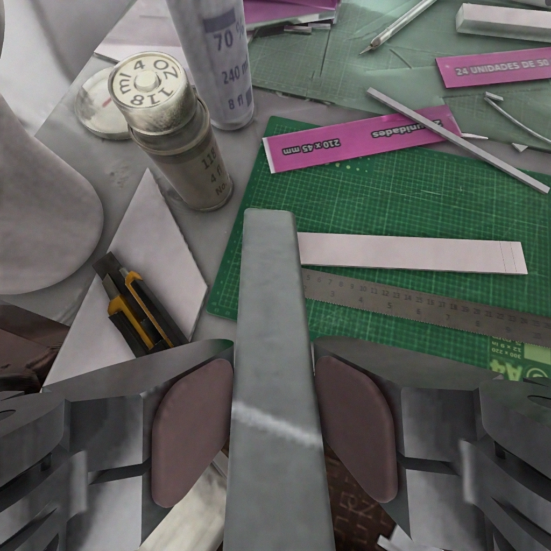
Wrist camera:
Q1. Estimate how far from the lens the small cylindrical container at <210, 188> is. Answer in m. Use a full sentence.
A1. The distance from the camera to the small cylindrical container at <210, 188> is 0.163 m.

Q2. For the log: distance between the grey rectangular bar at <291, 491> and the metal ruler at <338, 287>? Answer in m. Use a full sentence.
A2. The vector from the grey rectangular bar at <291, 491> to the metal ruler at <338, 287> has a length of 0.135 m.

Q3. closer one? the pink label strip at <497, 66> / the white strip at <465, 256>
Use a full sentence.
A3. Depth-wise, of the pink label strip at <497, 66> and the white strip at <465, 256>, the nearer is the white strip.

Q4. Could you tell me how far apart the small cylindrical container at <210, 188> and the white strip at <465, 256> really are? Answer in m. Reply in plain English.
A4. Straight-line distance, the small cylindrical container at <210, 188> to the white strip at <465, 256>: 0.237 m.

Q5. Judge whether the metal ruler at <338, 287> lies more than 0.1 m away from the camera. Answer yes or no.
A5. Yes.

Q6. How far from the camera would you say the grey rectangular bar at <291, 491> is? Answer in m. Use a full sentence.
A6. The camera depth at the grey rectangular bar at <291, 491> is 0.058 m.

